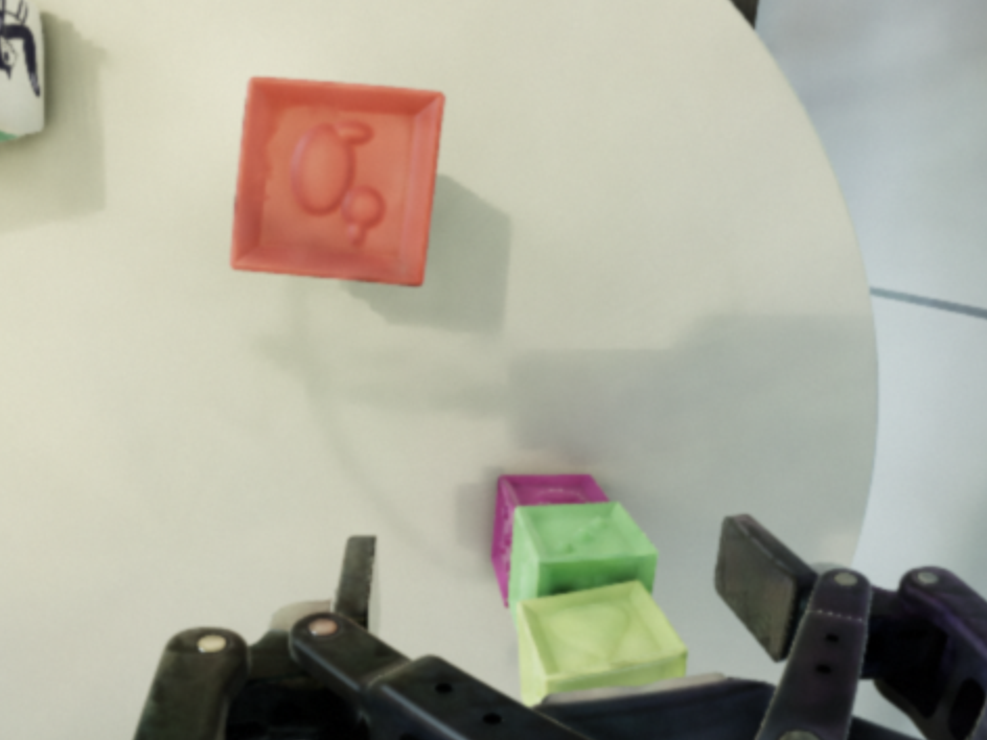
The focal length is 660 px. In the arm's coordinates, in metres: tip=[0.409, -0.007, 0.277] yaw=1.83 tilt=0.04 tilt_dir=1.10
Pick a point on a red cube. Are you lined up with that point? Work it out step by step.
Red cube: pixel (310, 191)
Where the gripper would land: (465, 375)
Error right in the image ≈ -0.059 m
Error up in the image ≈ 0.090 m
Image right, in the arm's axes = (cos(yaw), sin(yaw)) = (cos(1.83), sin(1.83)) = (-0.256, 0.967)
Image up, in the arm's axes = (-sin(yaw), cos(yaw)) = (-0.967, -0.256)
Move = error right · image right + error up · image up = -0.059 · (-0.256, 0.967) + 0.090 · (-0.967, -0.256) = (-0.072, -0.080) m
Goal = tip + move = (0.409, -0.007) + (-0.072, -0.080) = (0.337, -0.087) m
Distance to move = √((-0.072)² + (-0.080)²) = 0.108 m
Lined up (within 0.02 m)? 0.108 ≥ 0.02, so no
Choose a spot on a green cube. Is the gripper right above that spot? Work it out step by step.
Green cube: pixel (565, 555)
Where the gripper would land: (465, 375)
Error right in the image ≈ 0.032 m
Error up in the image ≈ -0.056 m
Image right, in the arm's axes = (cos(yaw), sin(yaw)) = (cos(1.83), sin(1.83)) = (-0.256, 0.967)
Image up, in the arm's axes = (-sin(yaw), cos(yaw)) = (-0.967, -0.256)
Move = error right · image right + error up · image up = 0.032 · (-0.256, 0.967) + (-0.056) · (-0.967, -0.256) = (0.046, 0.045) m
Goal = tip + move = (0.409, -0.007) + (0.046, 0.045) = (0.455, 0.038) m
Distance to move = √(0.046² + 0.045²) = 0.064 m
Lined up (within 0.02 m)? 0.064 ≥ 0.02, so no
